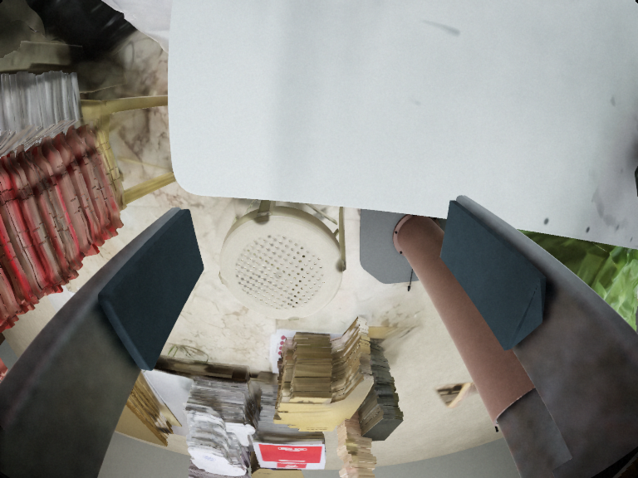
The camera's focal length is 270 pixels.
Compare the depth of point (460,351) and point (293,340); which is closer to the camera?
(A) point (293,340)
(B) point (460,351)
(B) point (460,351)
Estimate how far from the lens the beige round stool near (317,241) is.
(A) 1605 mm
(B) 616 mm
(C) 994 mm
(B) 616 mm
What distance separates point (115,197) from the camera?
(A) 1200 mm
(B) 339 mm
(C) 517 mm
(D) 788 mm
(C) 517 mm
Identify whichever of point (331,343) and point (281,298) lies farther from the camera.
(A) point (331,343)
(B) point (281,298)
(A) point (331,343)
